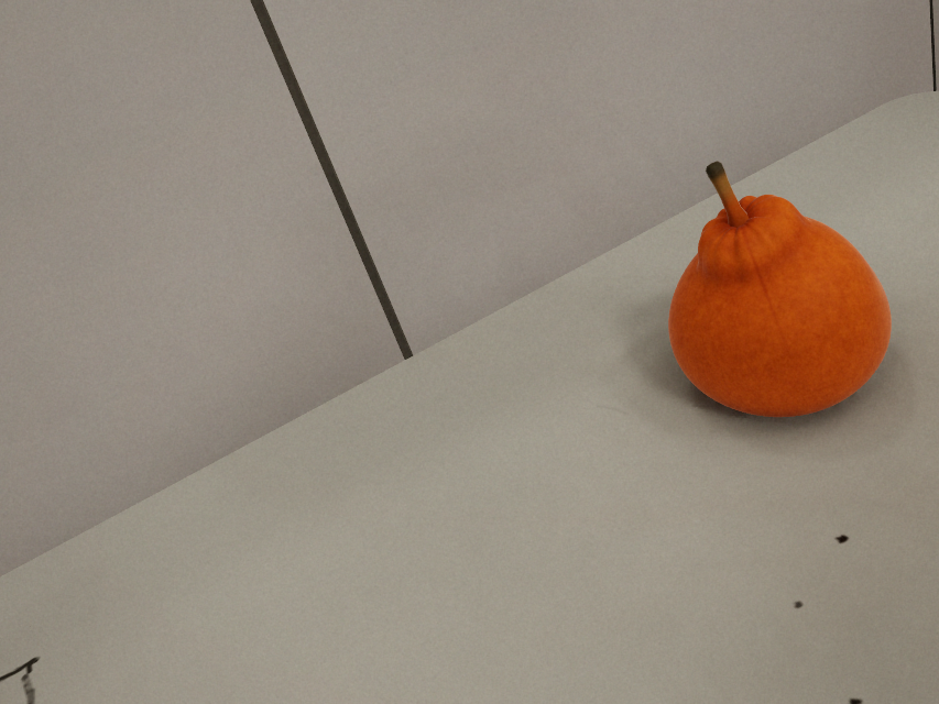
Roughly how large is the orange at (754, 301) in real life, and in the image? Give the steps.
Real size: about 7.8 cm
Opposite edges: (689, 265), (875, 370)
Size in pixels = sqrt((875 - 689)^2 + (370 - 265)^2) = 214 px
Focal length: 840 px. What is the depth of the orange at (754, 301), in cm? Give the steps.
Depth = focal length * real size / size in pixels = 840 * 7.8 / 214 = 30.6 cm
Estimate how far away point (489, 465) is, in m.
0.356
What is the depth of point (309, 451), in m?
0.399
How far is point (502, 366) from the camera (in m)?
0.410
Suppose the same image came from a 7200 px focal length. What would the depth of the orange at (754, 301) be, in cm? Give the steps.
Depth = focal length * real size / size in pixels = 7200 * 7.8 / 214 = 262.4 cm
